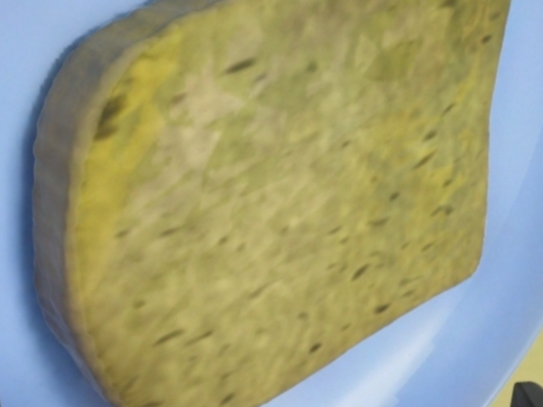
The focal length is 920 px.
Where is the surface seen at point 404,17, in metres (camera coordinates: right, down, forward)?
(0.027, -0.038, 0.185)

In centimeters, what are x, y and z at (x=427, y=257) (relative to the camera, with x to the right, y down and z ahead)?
(3.9, 1.4, 22.8)

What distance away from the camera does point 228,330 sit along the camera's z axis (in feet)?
0.622

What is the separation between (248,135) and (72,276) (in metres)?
0.041

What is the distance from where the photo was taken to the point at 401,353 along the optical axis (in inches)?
10.10

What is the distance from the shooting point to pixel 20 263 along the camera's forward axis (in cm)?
16.8

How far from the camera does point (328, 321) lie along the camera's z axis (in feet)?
0.690

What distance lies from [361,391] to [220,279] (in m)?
0.085

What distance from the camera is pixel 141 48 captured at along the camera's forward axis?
14.5cm

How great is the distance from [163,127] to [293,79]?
0.029 m

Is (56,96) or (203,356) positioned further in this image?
(203,356)

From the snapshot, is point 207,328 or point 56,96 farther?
point 207,328

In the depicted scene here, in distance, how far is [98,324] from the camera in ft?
0.545

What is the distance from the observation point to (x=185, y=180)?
16.5 cm

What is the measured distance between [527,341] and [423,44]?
0.103 m

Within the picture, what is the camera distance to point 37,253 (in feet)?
0.542

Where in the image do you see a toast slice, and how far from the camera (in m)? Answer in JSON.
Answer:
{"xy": [288, 231], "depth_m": 0.191}

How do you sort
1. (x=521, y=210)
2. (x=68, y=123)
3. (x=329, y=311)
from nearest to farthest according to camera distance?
1. (x=68, y=123)
2. (x=329, y=311)
3. (x=521, y=210)
